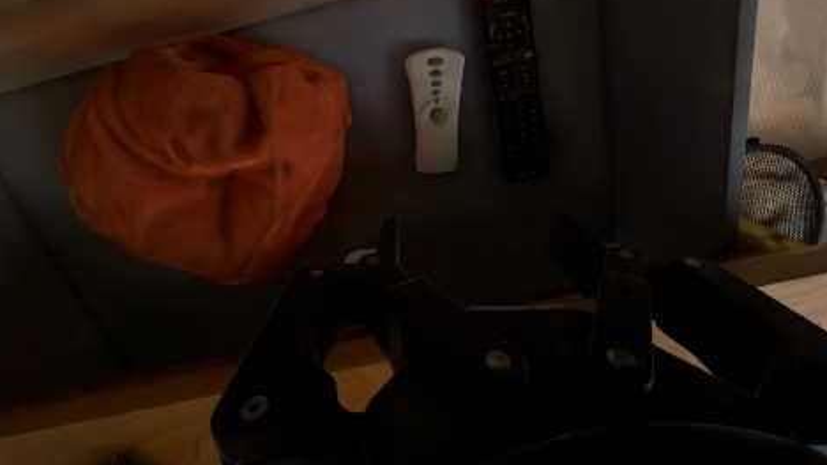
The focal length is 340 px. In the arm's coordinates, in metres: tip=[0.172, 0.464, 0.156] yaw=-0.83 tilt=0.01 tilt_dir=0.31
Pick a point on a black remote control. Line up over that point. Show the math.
Black remote control: pixel (508, 15)
Spot straight below the gripper: (435, 145)
Offset right in the picture ≈ 0.072 m
Offset up in the picture ≈ 0.126 m
Picture right, in the arm's axes = (cos(yaw), sin(yaw)) = (cos(-0.83), sin(-0.83)) = (0.675, -0.738)
Picture up, in the arm's axes = (-sin(yaw), cos(yaw)) = (0.738, 0.675)
Move = offset right × picture right + offset up × picture up = 0.072 × (0.675, -0.738) + 0.126 × (0.738, 0.675) = (0.142, 0.032) m
Goal = tip + move = (0.172, 0.464) + (0.142, 0.032) = (0.314, 0.496) m
Distance to move = √(0.142² + 0.032²) = 0.146 m
Already lined up (within 0.02 m)? 0.146 ≥ 0.02, so no
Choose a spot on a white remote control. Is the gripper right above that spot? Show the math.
White remote control: pixel (444, 83)
Spot straight below the gripper: (435, 145)
Offset right in the picture ≈ 0.009 m
Offset up in the picture ≈ 0.063 m
Picture right, in the arm's axes = (cos(yaw), sin(yaw)) = (cos(-0.83), sin(-0.83)) = (0.675, -0.738)
Picture up, in the arm's axes = (-sin(yaw), cos(yaw)) = (0.738, 0.675)
Move = offset right × picture right + offset up × picture up = 0.009 × (0.675, -0.738) + 0.063 × (0.738, 0.675) = (0.053, 0.036) m
Goal = tip + move = (0.172, 0.464) + (0.053, 0.036) = (0.225, 0.500) m
Distance to move = √(0.053² + 0.036²) = 0.064 m
Lined up (within 0.02 m)? 0.064 ≥ 0.02, so no
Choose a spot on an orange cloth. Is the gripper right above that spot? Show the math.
Orange cloth: pixel (191, 149)
Spot straight below the gripper: (435, 145)
Offset right in the picture ≈ -0.187 m
Offset up in the picture ≈ 0.026 m
Picture right, in the arm's axes = (cos(yaw), sin(yaw)) = (cos(-0.83), sin(-0.83)) = (0.675, -0.738)
Picture up, in the arm's axes = (-sin(yaw), cos(yaw)) = (0.738, 0.675)
Move = offset right × picture right + offset up × picture up = -0.187 × (0.675, -0.738) + 0.026 × (0.738, 0.675) = (-0.107, 0.156) m
Goal = tip + move = (0.172, 0.464) + (-0.107, 0.156) = (0.065, 0.620) m
Distance to move = √((-0.107)² + 0.156²) = 0.189 m
Lined up (within 0.02 m)? 0.189 ≥ 0.02, so no
